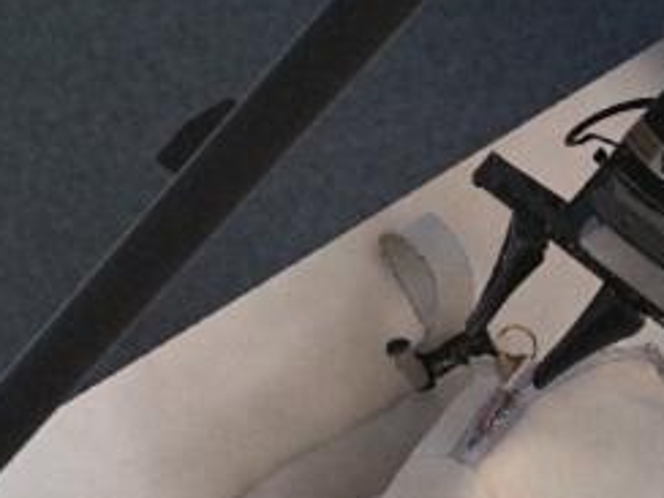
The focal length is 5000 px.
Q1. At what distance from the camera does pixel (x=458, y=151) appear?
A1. 414 cm

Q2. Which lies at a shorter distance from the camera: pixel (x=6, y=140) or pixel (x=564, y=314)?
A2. pixel (x=564, y=314)

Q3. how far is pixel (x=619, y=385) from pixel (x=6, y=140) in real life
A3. 108 cm

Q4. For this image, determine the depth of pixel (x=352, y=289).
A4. 311 cm

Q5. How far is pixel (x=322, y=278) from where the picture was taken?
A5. 310 cm

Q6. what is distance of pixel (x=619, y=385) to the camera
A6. 299 cm

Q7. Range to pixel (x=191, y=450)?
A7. 301 cm

